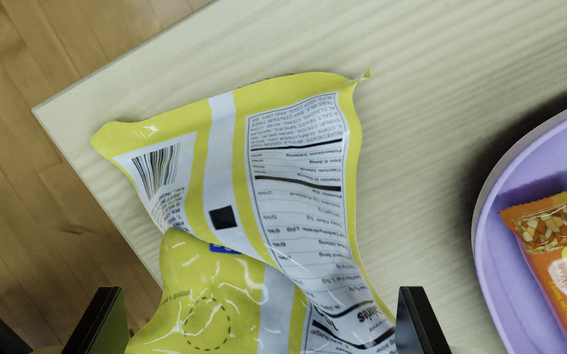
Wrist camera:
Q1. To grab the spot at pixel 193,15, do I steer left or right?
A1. left

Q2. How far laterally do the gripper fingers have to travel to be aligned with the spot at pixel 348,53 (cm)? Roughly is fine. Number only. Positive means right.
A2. 4

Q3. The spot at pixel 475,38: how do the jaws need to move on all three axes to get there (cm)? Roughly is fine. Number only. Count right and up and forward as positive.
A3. [9, 7, 9]

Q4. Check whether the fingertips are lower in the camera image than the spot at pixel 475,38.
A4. yes

